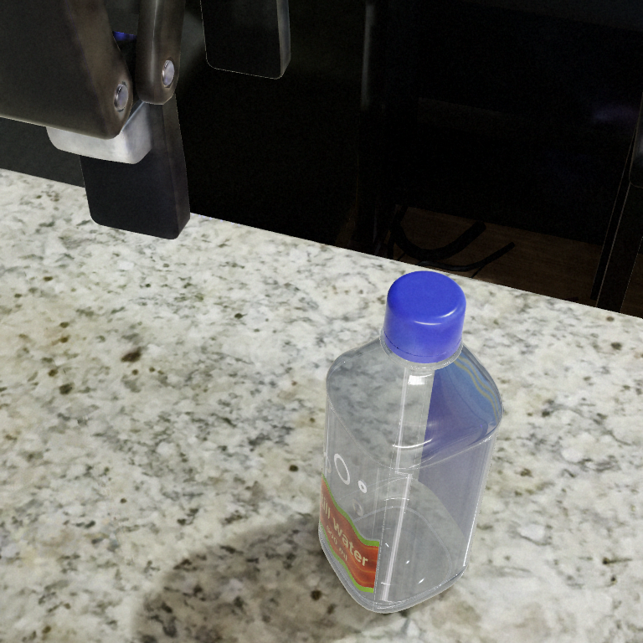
> What's the depth to the bottle at (400, 558)? Answer in a sentence.
The range from the camera to the bottle at (400, 558) is 0.48 m.
> Tell me how far into the scene the spot at (374, 568) sits, measured from the camera. Answer in a sentence.
From the viewpoint of this photo, the spot at (374, 568) is 0.48 m away.
> Find the depth of the spot at (557, 432). Answer in a sentence.
The depth of the spot at (557, 432) is 0.60 m.
> the depth at the spot at (586, 101)? Answer in a sentence.
The camera sees the spot at (586, 101) at a depth of 1.96 m.
> Is the distance from the camera to the spot at (68, 636) smaller than the distance from the camera to the spot at (234, 202)? (Y/N)
Y
> So how far is the spot at (425, 100) from the bottle at (400, 558)? Answer in a sentence.
Going straight from the spot at (425, 100) to the bottle at (400, 558) covers 1.79 m.
